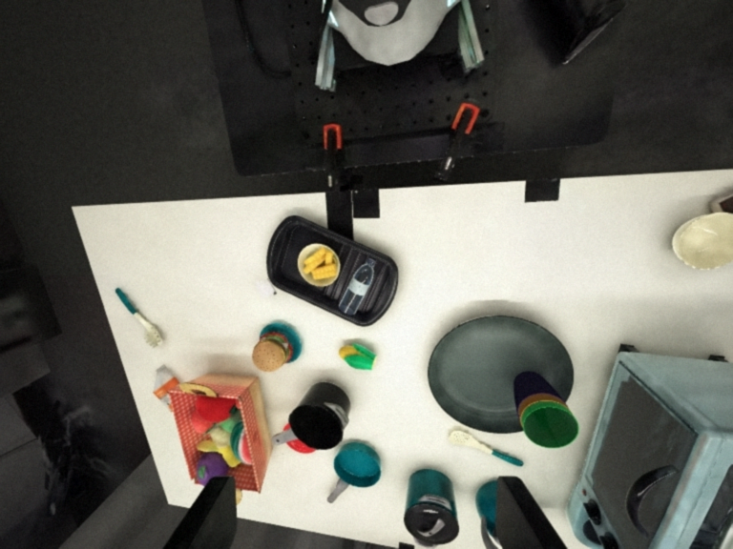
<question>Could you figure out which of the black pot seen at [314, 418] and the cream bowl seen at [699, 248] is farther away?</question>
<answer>The black pot.</answer>
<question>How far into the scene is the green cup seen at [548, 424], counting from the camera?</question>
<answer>About 508mm.</answer>
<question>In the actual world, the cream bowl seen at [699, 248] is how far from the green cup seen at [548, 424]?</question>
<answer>About 362mm.</answer>
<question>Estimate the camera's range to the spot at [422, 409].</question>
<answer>About 644mm.</answer>
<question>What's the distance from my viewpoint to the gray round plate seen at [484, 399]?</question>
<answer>About 601mm.</answer>
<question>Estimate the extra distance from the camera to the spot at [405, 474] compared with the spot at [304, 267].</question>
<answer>About 131mm.</answer>
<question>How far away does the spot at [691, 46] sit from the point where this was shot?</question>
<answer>About 965mm.</answer>
